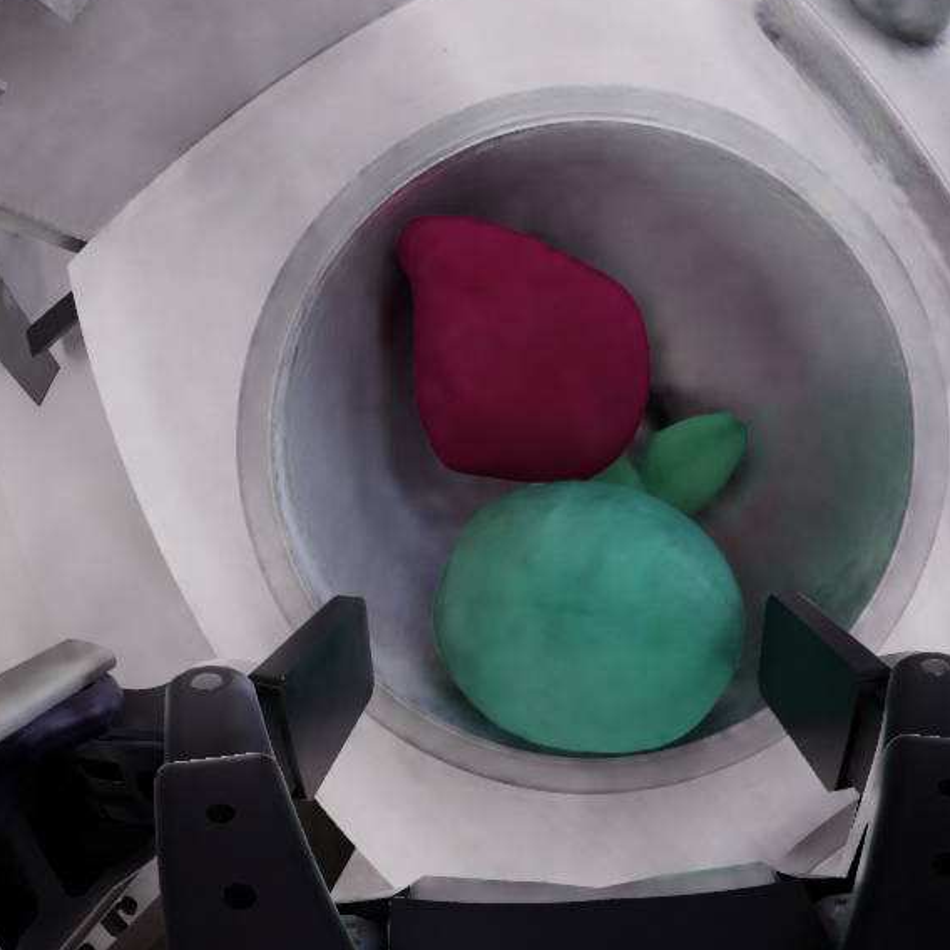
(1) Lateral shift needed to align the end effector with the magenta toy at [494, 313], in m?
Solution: Left 0.016 meters
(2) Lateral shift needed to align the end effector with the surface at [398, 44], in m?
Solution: Left 0.042 meters
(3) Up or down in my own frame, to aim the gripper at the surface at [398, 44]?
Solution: Up
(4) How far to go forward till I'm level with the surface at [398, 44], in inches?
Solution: 0.5 inches
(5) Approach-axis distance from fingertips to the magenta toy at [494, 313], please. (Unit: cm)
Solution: 1.2 centimeters
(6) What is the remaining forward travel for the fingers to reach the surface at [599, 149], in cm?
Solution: 2.1 centimeters
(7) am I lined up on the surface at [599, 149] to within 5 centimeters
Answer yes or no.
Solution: No
